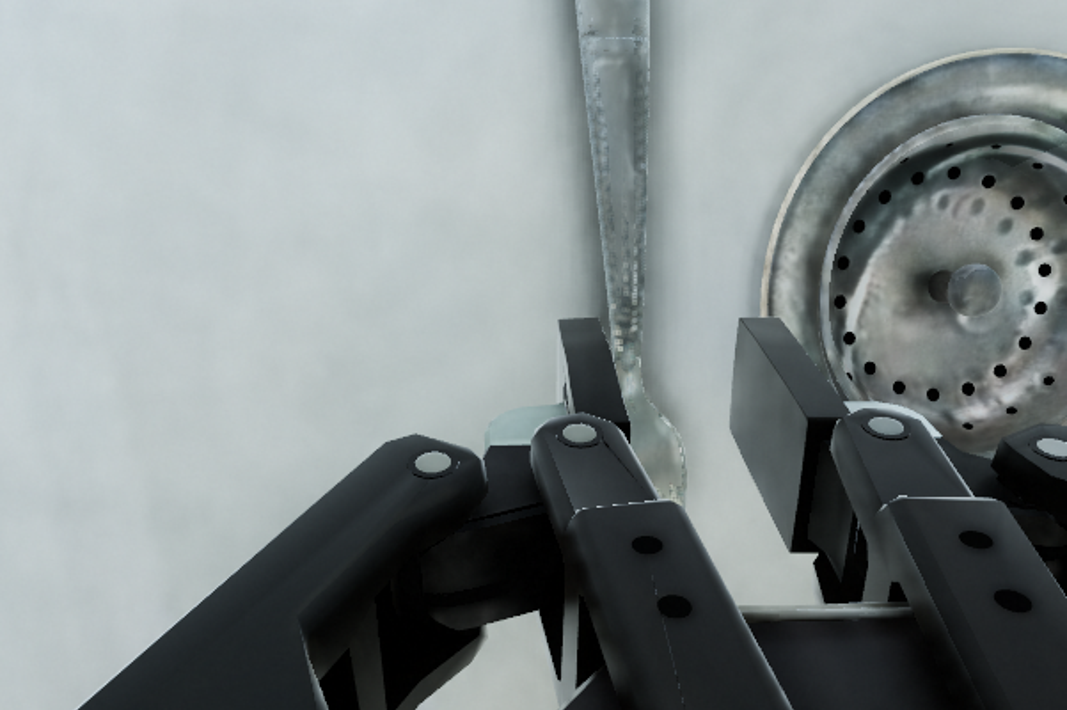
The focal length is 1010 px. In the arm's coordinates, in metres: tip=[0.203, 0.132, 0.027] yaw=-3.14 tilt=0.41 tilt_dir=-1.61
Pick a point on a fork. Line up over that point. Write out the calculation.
Fork: pixel (602, 23)
Where the gripper would land: (622, 362)
Error right in the image: about -0.003 m
Error up in the image: about 0.072 m
Image right, in the arm's axes = (cos(yaw), sin(yaw)) = (cos(-3.14), sin(-3.14)) = (-1.000, -0.002)
Image up, in the arm's axes = (-sin(yaw), cos(yaw)) = (0.002, -1.000)
Move = error right * image right + error up * image up = -0.003 * (-1.000, -0.002) + 0.072 * (0.002, -1.000) = (0.003, -0.072) m
Goal = tip + move = (0.203, 0.132) + (0.003, -0.072) = (0.206, 0.060) m
Distance to move = sqrt(0.003^2 + (-0.072)^2) = 0.072 m
Lined up before the move (within 0.02 m)? 0.072 >= 0.02, so no
